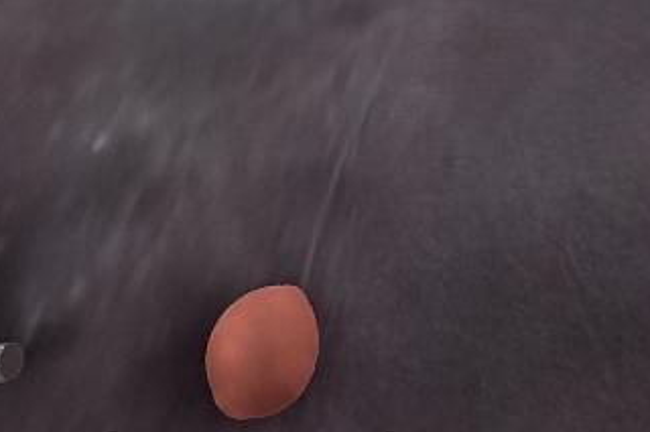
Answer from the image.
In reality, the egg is 42mm wide.
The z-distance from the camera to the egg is 117mm.
